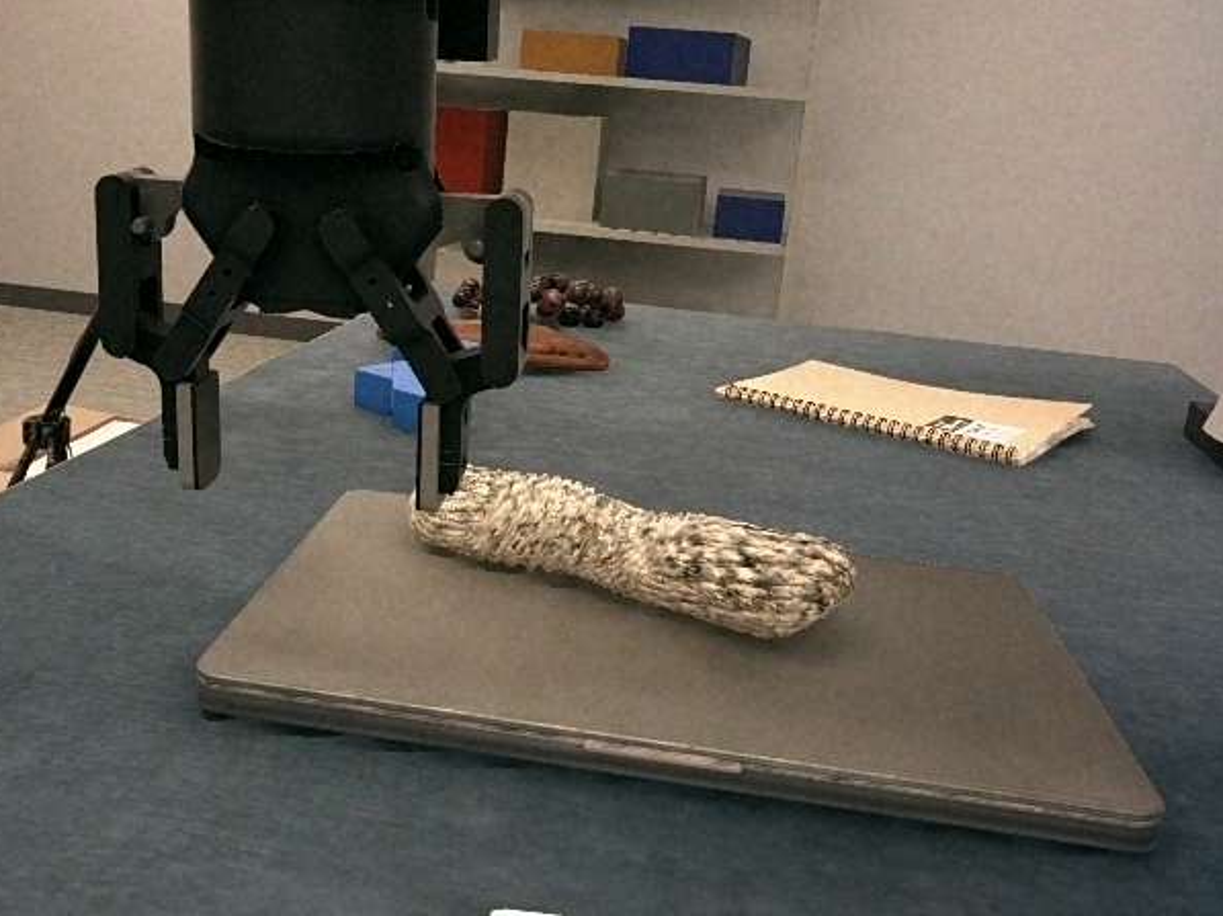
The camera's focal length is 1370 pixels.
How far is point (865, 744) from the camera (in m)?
0.429
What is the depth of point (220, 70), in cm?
39.4
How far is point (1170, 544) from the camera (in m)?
0.714
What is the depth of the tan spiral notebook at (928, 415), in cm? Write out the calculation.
Actual size ≈ 22.4 cm
Opposite edges: (729, 384), (1066, 437)
Size in the image = √((1066 - 729)² + (437 - 384)²) = 341 px
Depth = focal length · actual size / size in the image = 1370 · 22.4 / 341 = 90.0 cm
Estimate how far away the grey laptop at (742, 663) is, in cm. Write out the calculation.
Actual size ≈ 30.2 cm
Opposite edges: (260, 590), (1112, 720)
Size in the image = √((1112 - 260)² + (720 - 590)²) = 862 px
Depth = focal length · actual size / size in the image = 1370 · 30.2 / 862 = 48.0 cm
